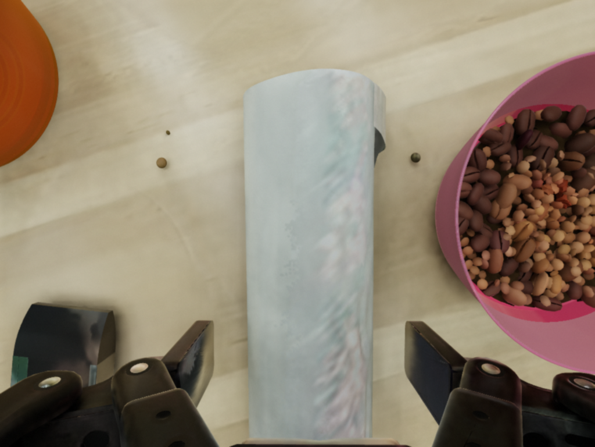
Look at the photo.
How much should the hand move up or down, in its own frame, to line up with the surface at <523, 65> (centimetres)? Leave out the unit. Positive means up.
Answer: 12.6
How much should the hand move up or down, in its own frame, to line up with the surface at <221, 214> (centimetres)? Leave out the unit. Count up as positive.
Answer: 5.0
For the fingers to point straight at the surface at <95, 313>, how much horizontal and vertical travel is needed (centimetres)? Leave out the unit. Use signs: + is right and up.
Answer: [-10.5, 0.1]
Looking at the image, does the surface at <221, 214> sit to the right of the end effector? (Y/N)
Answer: N.
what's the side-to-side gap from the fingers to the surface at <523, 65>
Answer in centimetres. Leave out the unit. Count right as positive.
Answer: 11.1
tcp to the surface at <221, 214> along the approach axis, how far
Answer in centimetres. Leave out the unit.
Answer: 3.5
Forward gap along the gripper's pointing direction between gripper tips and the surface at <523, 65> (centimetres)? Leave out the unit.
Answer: 3.4
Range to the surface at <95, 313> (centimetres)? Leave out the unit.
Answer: 15.9
